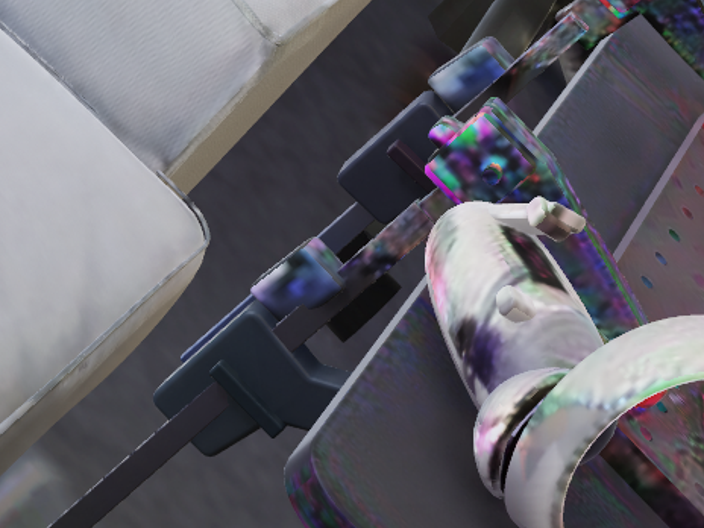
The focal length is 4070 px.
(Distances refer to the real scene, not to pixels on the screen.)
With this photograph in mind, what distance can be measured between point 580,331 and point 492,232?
0.156 feet

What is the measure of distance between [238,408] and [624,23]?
26.7 centimetres

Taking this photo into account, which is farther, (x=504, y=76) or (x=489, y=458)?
(x=504, y=76)

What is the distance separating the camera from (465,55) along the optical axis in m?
1.557

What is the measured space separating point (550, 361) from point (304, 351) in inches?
5.80

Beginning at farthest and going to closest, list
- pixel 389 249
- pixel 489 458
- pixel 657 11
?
pixel 657 11 > pixel 389 249 > pixel 489 458

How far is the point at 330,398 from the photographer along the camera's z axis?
4.424 ft

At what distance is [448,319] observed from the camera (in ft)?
4.137

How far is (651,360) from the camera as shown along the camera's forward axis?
119.2 centimetres

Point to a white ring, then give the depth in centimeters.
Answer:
[566,421], 119.3 centimeters

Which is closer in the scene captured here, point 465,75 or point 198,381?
point 198,381

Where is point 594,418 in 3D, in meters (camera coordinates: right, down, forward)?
(0.071, 0.045, 1.189)

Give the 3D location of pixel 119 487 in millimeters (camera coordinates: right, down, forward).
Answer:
(-79, 76, 1379)

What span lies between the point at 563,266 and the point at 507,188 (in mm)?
31

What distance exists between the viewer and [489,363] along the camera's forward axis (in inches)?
48.81

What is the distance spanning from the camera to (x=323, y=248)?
4.408ft

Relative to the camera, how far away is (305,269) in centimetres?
133.6

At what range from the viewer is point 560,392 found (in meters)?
1.197
